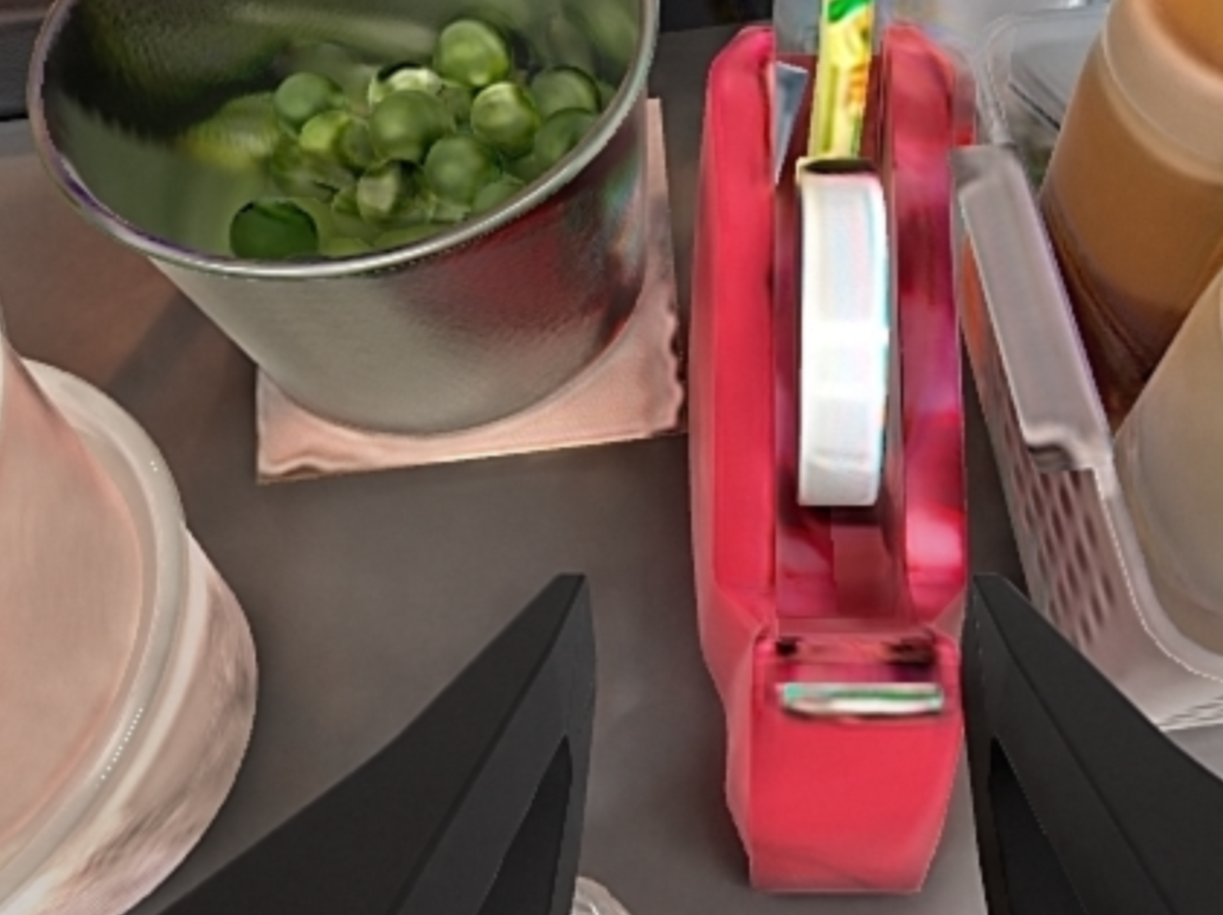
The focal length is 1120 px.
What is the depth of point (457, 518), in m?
0.33
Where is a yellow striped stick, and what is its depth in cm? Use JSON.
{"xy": [840, 56], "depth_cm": 29.9}
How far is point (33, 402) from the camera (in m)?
0.20
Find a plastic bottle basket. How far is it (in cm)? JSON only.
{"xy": [1003, 318], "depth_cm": 23.1}
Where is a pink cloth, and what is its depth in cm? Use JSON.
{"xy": [631, 393], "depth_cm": 35.3}
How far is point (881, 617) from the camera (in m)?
0.28
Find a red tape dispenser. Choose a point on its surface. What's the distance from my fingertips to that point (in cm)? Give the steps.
Where the fingertips would meet: at (778, 622), depth ≈ 11.0 cm
Red tape dispenser: at (788, 271), depth ≈ 34.0 cm
Forward = object depth - fingertip depth = 34.0 - 11.0 = 23.0 cm
Right of the fingertips ≈ 0.7 cm
Down from the fingertips ≈ -4.5 cm
Total distance = sqrt(forward^2 + right^2 + down^2) = sqrt(23.0^2 + 0.7^2 + (-4.5)^2) = 23.4 cm
